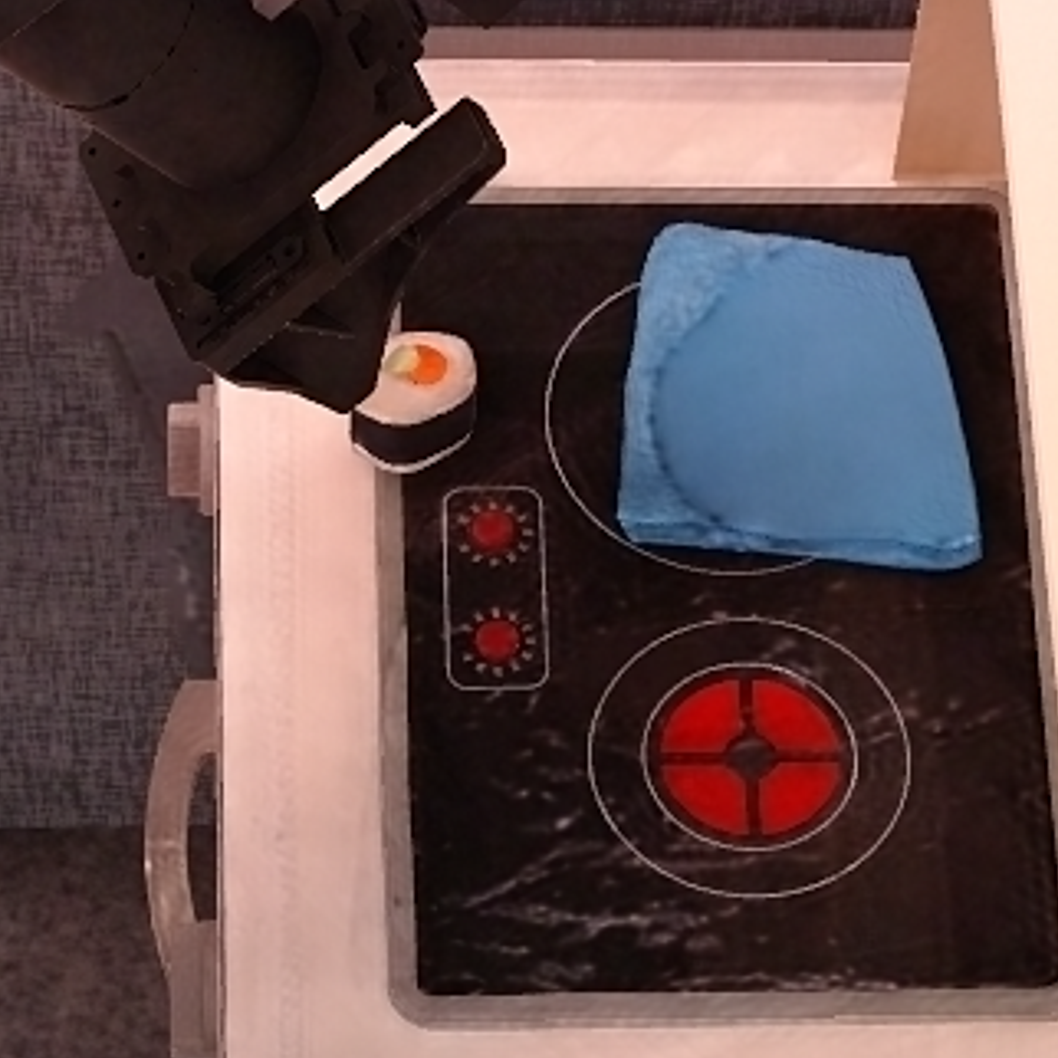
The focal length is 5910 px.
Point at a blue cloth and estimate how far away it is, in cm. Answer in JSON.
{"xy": [747, 451], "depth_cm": 172.1}
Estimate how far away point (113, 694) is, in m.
2.281
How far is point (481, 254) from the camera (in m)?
1.760
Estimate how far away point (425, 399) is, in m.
1.703
